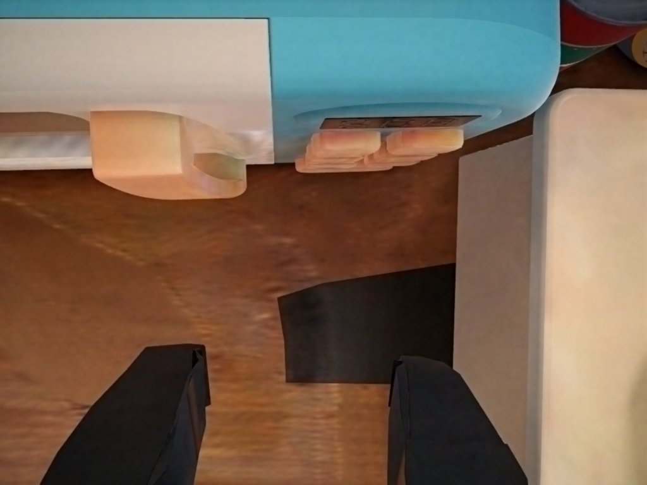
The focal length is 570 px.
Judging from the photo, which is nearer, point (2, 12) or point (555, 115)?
point (2, 12)

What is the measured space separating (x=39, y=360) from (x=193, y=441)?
0.534 feet

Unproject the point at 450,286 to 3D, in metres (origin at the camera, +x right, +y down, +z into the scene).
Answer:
(0.055, 0.019, 0.246)

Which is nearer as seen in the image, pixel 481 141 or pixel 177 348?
pixel 177 348

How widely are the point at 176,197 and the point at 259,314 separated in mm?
104

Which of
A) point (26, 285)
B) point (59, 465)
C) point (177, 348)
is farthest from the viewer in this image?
point (26, 285)

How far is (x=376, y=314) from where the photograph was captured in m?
0.245

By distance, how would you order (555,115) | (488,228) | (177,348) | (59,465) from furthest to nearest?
(488,228) → (555,115) → (177,348) → (59,465)

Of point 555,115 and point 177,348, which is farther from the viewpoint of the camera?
point 555,115

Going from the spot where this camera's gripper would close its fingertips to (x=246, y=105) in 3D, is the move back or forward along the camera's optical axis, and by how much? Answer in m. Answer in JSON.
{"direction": "back", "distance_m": 0.020}

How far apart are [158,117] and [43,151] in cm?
10.9

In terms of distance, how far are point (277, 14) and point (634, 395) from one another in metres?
0.130

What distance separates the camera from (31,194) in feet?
0.766

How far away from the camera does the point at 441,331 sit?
0.247m

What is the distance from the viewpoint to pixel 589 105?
143 millimetres

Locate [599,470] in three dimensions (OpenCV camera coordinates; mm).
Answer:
(72, 59, 148)

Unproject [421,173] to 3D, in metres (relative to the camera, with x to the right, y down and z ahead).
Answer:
(0.042, -0.030, 0.243)

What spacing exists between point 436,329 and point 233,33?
0.184 metres

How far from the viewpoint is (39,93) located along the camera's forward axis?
0.090 meters

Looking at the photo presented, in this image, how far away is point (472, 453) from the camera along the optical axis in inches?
3.36

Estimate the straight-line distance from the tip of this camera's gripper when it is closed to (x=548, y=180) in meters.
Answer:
0.079

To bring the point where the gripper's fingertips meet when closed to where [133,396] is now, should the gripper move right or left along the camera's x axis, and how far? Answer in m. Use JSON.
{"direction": "left", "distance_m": 0.027}

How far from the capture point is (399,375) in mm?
106

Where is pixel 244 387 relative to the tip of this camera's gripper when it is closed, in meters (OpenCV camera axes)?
(-0.029, 0.035, 0.123)

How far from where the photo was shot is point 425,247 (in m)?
0.245

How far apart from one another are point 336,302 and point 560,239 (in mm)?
116

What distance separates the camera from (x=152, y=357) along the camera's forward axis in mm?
104
